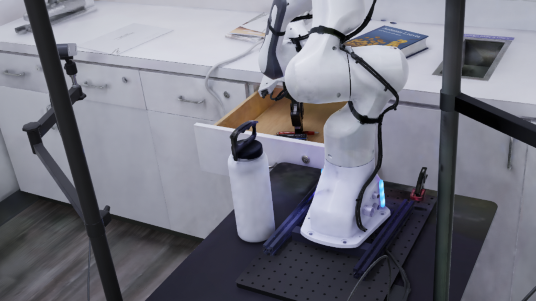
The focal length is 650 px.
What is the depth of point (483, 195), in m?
1.91
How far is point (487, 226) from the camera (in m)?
1.47
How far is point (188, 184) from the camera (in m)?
2.51
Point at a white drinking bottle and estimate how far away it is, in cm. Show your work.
Position in the image: (244, 193)
Endpoints: (232, 198), (271, 194)
Size in the image = sqrt((271 - 232)^2 + (198 - 194)^2) = 39 px
Physical size: about 8.7 cm
Depth = focal length * physical size / size in the image = 650 * 8.7 / 39 = 145.0 cm
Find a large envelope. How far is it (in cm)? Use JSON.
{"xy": [134, 34], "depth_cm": 255.8}
